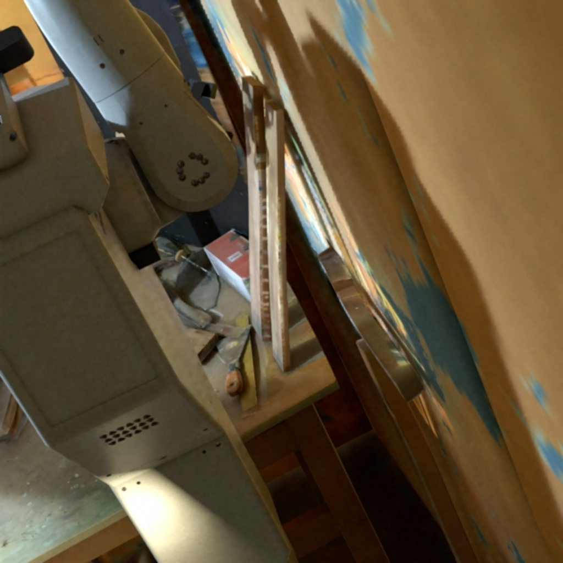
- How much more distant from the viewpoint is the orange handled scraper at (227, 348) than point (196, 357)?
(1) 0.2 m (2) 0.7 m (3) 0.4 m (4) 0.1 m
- (3) 0.4 m
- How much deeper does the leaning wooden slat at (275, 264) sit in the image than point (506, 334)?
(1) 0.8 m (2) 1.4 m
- (1) 0.8 m
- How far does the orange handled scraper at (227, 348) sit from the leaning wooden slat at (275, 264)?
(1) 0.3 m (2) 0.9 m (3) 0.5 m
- (1) 0.3 m
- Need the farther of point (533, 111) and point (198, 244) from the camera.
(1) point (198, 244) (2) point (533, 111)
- (1) point (198, 244)
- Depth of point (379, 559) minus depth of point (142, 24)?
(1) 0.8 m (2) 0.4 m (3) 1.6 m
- (1) 0.8 m
